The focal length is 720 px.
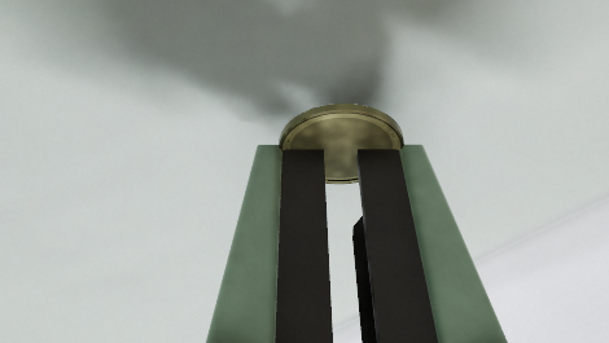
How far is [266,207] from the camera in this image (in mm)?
114

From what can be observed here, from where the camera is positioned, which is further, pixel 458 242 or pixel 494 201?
pixel 494 201

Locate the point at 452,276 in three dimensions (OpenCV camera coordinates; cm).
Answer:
(2.1, 1.5, 10.1)

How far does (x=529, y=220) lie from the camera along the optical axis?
0.206 metres

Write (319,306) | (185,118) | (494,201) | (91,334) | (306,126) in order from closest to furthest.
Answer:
(319,306) → (306,126) → (185,118) → (494,201) → (91,334)

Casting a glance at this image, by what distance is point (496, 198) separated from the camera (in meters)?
0.194

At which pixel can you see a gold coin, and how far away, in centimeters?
(340,130), 12.5 centimeters

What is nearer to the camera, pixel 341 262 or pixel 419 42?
pixel 419 42

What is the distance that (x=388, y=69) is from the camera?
5.82 inches

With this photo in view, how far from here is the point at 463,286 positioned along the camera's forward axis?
9.9cm

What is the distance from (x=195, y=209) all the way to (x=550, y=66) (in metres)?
0.090

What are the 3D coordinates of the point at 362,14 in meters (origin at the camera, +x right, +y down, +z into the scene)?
(0.011, -0.030, 0.135)

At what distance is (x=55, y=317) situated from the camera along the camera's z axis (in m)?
0.215

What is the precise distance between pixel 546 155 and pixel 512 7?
0.179 feet

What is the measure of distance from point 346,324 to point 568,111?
11.4 centimetres

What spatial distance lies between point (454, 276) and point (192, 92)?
0.070 m

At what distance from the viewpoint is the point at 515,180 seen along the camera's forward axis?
0.188m

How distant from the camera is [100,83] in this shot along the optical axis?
0.140m
